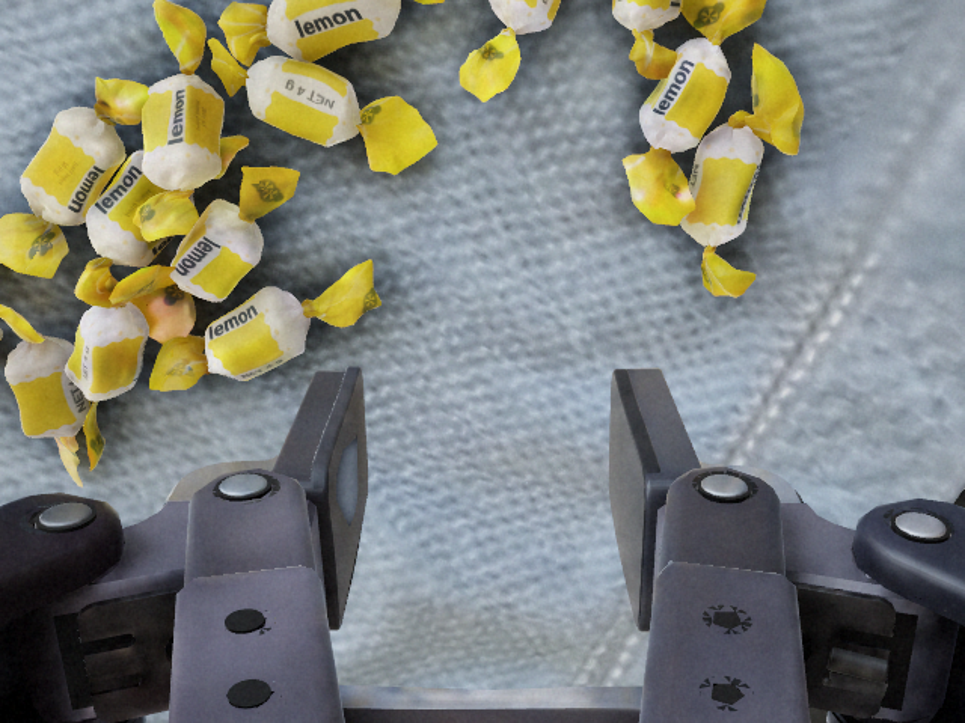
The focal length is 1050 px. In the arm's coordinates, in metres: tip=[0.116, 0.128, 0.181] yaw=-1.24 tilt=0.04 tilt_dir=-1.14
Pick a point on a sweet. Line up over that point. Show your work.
Sweet: at (780, 101)
Where the gripper would land: (470, 255)
Gap right in the picture ≈ 0.067 m
Gap up in the picture ≈ 0.037 m
Picture right, in the arm's axes = (cos(yaw), sin(yaw)) = (cos(-1.24), sin(-1.24)) = (0.325, -0.946)
Picture up, in the arm's axes = (-sin(yaw), cos(yaw)) = (0.946, 0.325)
Move = gap right × picture right + gap up × picture up = 0.067 × (0.325, -0.946) + 0.037 × (0.946, 0.325) = (0.057, -0.051) m
Target = tip + move = (0.116, 0.128) + (0.057, -0.051) = (0.173, 0.077) m
Length of the move = √(0.057² + (-0.051)²) = 0.076 m
Lined up already (within 0.02 m)? 0.076 ≥ 0.02, so no
